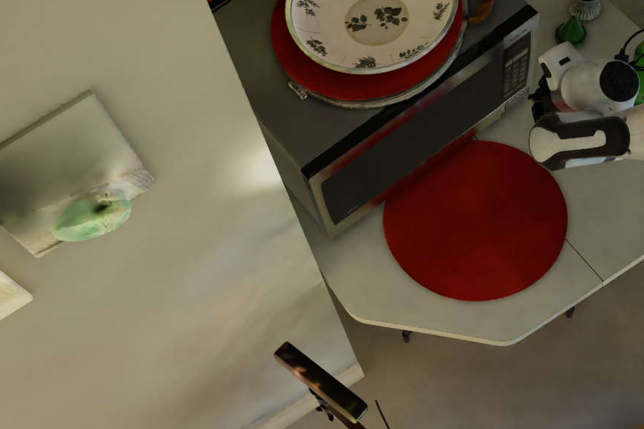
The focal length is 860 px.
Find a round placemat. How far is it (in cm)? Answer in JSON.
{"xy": [428, 81], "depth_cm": 162.0}
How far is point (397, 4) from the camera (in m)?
1.695
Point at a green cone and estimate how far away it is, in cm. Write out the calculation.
Pixel: (567, 33)
Endpoints: (562, 23), (579, 47)
Size in pixels = sqrt((579 - 562)**2 + (47 - 23)**2) = 29 px
True size ~ 6.5 cm
Depth = focal length * true size / size in pixels = 860 * 6.5 / 29 = 192.8 cm
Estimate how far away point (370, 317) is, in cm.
176.3
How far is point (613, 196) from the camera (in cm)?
176.5
